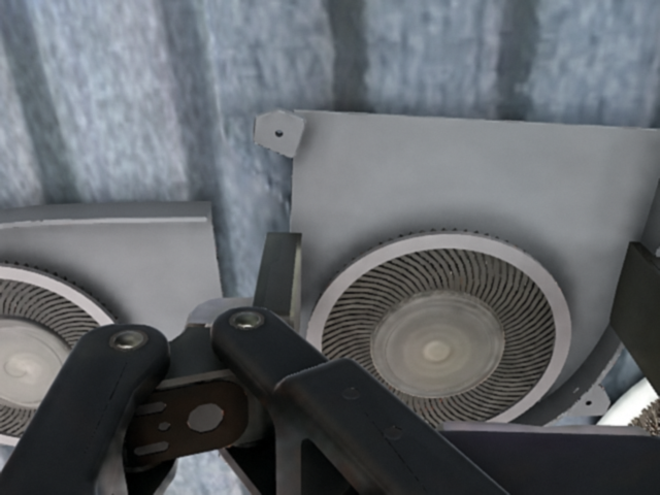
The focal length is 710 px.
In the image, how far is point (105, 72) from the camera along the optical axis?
0.155 m

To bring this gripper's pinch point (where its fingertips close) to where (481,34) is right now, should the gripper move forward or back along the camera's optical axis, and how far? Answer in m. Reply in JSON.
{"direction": "back", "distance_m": 0.023}

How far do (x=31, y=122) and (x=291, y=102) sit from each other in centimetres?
5.9

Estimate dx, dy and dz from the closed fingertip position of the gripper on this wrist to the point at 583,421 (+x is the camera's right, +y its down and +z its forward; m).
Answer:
(0.044, 0.049, 0.035)

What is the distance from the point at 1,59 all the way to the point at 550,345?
0.460 ft

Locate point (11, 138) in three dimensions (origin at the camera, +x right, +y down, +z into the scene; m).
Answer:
(-0.073, -0.025, 0.163)

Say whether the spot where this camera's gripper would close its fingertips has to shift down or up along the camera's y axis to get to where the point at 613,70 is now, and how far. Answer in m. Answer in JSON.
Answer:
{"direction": "up", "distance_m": 0.041}

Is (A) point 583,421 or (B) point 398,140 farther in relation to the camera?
(A) point 583,421

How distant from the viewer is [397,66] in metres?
0.154

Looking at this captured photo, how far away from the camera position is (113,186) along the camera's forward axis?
0.169 m

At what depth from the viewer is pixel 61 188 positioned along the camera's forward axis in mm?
170

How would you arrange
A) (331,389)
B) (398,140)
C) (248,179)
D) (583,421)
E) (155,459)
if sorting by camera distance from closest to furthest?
1. (331,389)
2. (155,459)
3. (398,140)
4. (248,179)
5. (583,421)

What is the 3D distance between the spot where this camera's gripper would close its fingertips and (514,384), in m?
0.035

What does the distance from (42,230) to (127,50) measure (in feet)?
0.168

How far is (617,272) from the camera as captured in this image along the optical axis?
0.539 ft

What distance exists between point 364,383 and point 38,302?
4.45 inches

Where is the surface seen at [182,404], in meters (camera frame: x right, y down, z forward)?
(-0.024, 0.025, 0.113)

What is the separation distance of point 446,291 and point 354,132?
0.042 m

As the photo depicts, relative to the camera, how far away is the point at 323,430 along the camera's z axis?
0.090 metres

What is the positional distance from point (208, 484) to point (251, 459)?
0.112 metres

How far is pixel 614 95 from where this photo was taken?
157 millimetres

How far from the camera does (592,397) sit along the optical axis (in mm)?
177

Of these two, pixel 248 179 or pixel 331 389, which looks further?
pixel 248 179

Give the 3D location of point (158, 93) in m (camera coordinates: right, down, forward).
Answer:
(-0.038, -0.034, 0.157)

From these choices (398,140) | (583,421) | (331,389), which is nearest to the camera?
(331,389)

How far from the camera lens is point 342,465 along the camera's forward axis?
87 millimetres

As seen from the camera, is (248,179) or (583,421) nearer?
(248,179)
